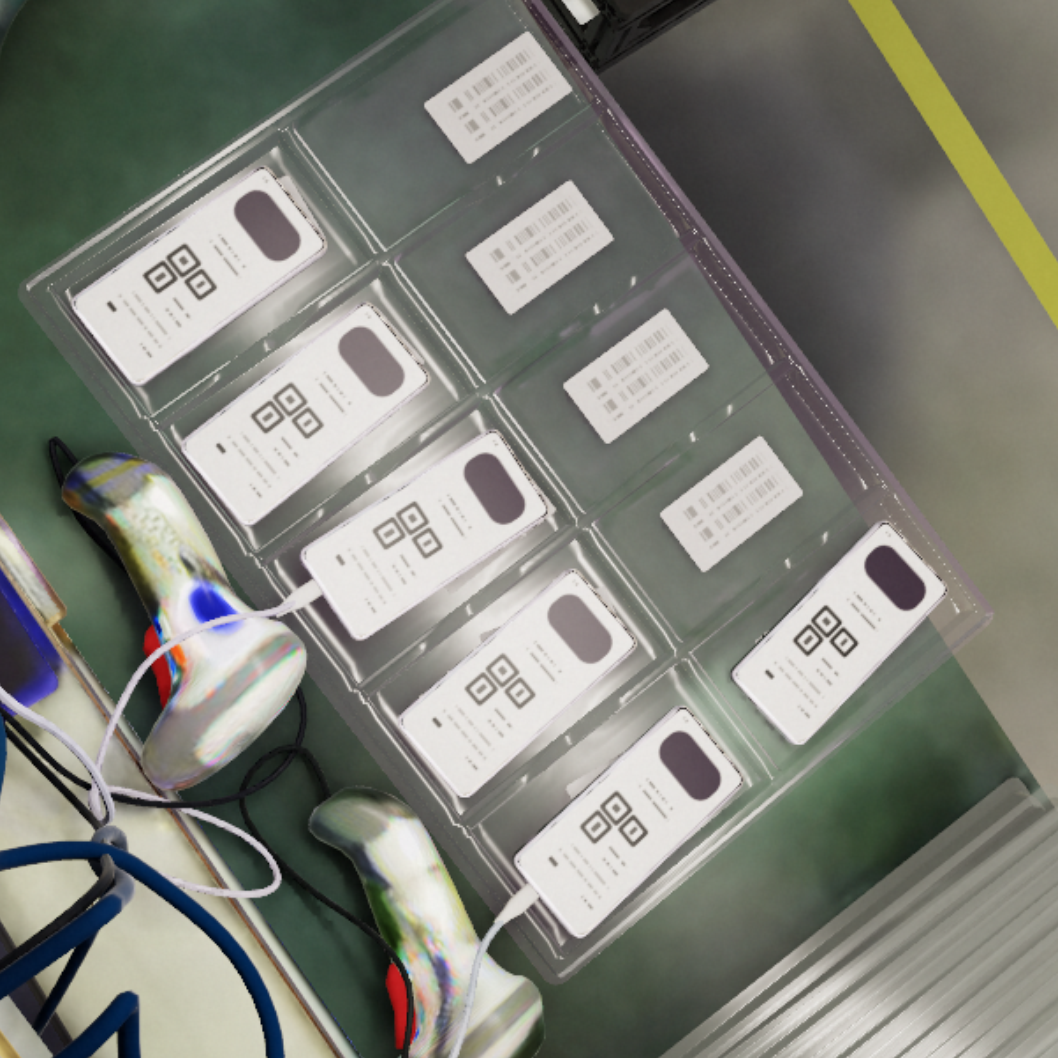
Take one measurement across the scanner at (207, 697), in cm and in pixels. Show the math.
True size ≈ 10.3 cm
Opposite edges: (140, 755), (289, 628)
Apparent size = √((289 − 140)² + (755 − 628)²) = 196 px
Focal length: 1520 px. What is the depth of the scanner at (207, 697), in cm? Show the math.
Depth = focal length × true size / apparent size = 1520 × 10.3 / 196 = 79.9 cm
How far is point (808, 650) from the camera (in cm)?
91.5
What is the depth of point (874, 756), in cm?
93.3
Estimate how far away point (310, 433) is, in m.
0.872
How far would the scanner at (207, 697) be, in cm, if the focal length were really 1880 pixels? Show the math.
Depth = focal length × true size / apparent size = 1880 × 10.3 / 196 = 98.8 cm
